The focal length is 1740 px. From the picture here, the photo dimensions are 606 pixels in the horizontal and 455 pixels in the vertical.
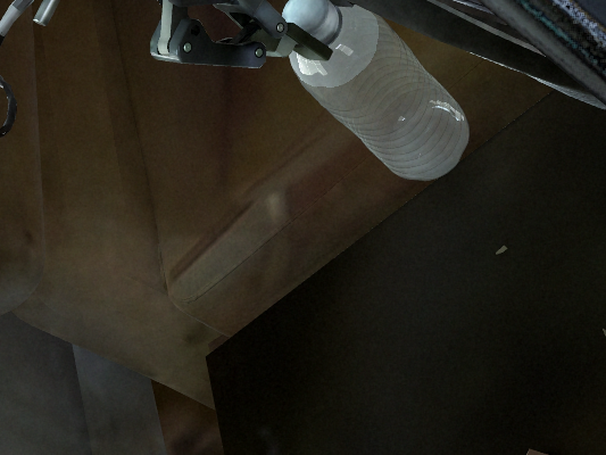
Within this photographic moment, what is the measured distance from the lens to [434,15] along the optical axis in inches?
27.17

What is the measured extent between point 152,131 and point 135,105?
0.063 metres

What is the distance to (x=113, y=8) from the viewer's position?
2.166m

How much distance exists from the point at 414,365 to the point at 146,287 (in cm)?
45.6

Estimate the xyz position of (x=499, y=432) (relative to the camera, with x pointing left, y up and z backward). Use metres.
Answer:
(-0.162, -0.170, -1.434)

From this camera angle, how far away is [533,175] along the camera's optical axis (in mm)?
1534

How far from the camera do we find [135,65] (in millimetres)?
2072

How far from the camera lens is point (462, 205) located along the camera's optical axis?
157.9 cm

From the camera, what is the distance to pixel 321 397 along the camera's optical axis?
1.596 metres

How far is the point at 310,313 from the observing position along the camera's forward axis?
1.655 meters

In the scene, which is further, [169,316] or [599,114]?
[169,316]

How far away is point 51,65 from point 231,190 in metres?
0.322

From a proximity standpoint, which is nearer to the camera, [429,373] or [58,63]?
[429,373]

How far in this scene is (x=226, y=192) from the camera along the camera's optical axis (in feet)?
6.064

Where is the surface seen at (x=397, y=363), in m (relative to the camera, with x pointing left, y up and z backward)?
(-0.084, -0.121, -1.548)

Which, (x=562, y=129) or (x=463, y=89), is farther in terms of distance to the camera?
(x=463, y=89)

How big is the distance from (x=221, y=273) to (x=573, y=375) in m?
0.514
